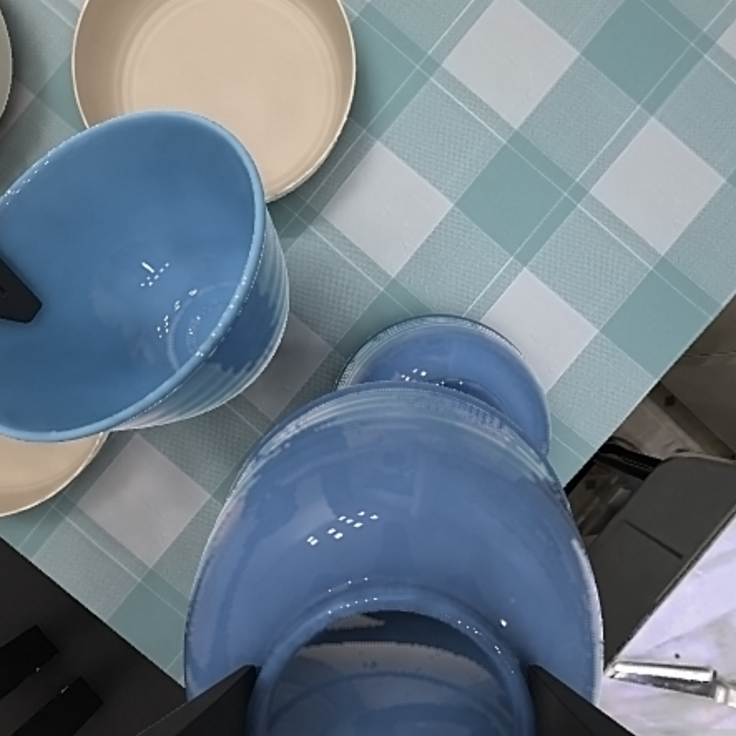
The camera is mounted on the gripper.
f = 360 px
Tell me the distance from the viewpoint to the fruit knife at (726, 690). (in metres)
From the lens, the fruit knife at (726, 690) is about 0.30 meters away.
Depth of the spot at (15, 422) minus depth of the blue bowl at (341, 583), in metres?
From the viewpoint, the spot at (15, 422) is farther than the blue bowl at (341, 583) by approximately 0.08 meters.
Let me know the depth of the spot at (442, 396). (in metres)
As far as I can tell, the spot at (442, 396) is 0.15 meters from the camera.
